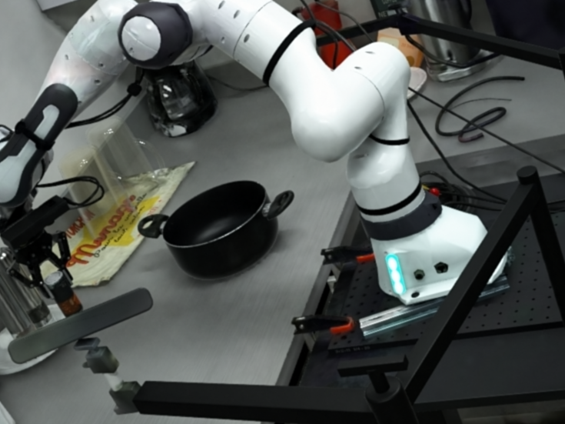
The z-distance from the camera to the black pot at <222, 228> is 230 centimetres.
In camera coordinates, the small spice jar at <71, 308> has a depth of 197 centimetres.
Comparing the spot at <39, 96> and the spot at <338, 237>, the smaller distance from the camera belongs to the spot at <39, 96>.
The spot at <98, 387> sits 196 centimetres from the camera.
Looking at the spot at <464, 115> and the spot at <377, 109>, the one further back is the spot at <464, 115>.
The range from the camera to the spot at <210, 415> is 114 centimetres.
